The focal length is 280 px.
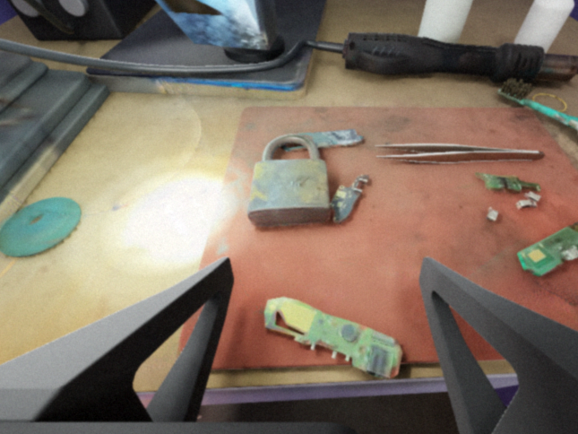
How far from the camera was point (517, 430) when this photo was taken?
59 mm

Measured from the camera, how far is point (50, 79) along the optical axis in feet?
0.868

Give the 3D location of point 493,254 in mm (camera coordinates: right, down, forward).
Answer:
(117, 21, 139)

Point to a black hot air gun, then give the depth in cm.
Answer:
(530,57), 20.9 cm

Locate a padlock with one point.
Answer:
(283,181)

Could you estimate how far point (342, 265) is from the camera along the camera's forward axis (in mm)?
147

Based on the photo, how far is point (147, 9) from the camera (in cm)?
39.4

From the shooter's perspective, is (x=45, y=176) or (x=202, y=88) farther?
(x=202, y=88)

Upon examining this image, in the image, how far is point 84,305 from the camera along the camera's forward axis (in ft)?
0.522

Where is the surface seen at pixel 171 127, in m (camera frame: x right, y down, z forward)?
(-0.090, -0.074, 0.242)

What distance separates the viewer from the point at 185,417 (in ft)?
0.317

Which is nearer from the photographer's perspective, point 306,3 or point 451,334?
point 451,334

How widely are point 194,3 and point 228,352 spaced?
8.00 inches

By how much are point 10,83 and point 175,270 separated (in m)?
0.223

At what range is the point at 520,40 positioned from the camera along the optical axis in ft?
0.797

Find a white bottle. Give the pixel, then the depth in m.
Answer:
(545, 13), 0.216 m

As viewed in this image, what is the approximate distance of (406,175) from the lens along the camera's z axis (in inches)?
7.04

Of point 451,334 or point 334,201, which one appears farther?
point 334,201

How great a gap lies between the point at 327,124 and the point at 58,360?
204mm

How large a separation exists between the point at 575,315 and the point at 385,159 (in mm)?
135
